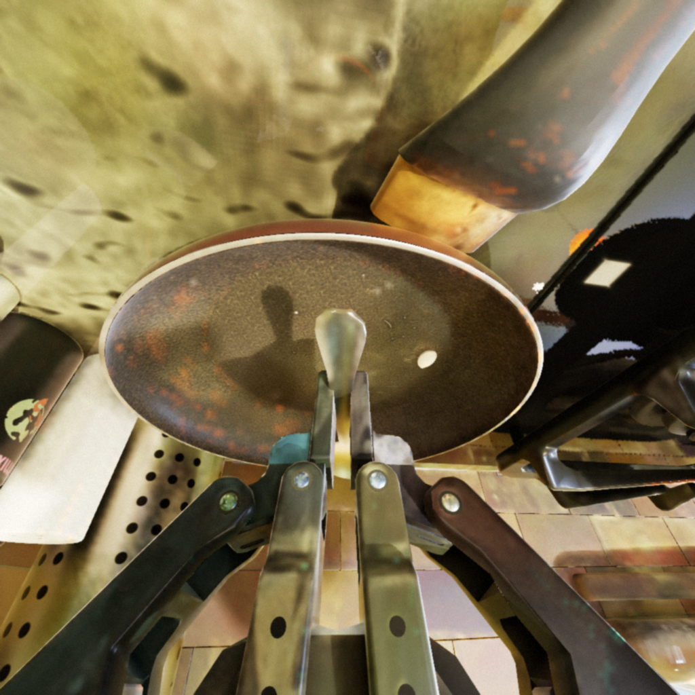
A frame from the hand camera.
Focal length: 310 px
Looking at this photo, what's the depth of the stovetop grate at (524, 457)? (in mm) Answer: 236
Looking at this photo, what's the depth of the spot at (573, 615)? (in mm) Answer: 63
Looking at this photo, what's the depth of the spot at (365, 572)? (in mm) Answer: 66
